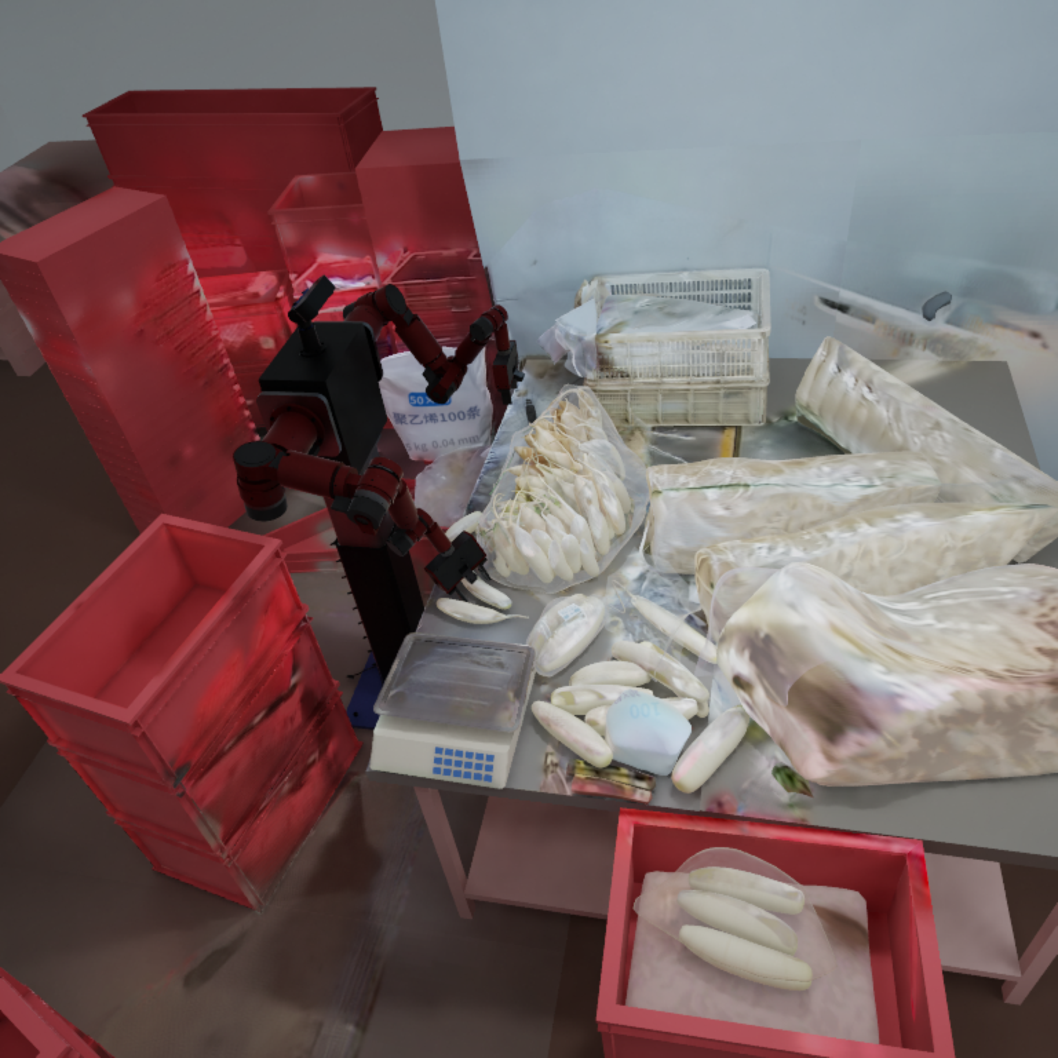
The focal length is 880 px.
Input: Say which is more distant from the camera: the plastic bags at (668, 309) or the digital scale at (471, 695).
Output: plastic bags
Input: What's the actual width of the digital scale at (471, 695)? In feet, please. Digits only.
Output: 1.2
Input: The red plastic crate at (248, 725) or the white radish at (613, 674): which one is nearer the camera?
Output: white radish
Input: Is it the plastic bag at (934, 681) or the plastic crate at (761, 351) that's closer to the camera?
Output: plastic bag
